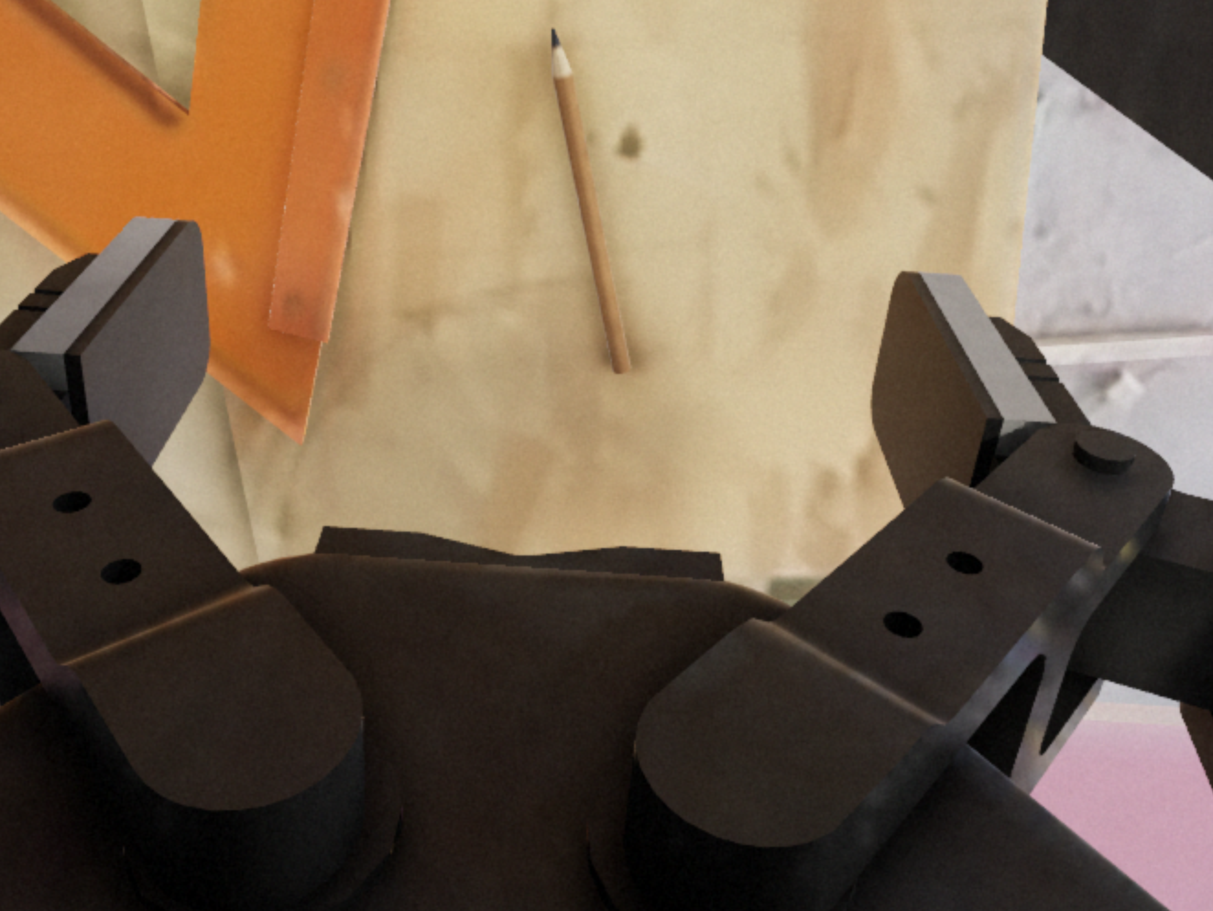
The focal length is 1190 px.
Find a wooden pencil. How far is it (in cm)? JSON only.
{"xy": [609, 325], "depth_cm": 45.7}
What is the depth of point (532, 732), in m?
0.07
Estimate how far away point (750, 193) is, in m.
0.44
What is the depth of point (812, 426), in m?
0.48
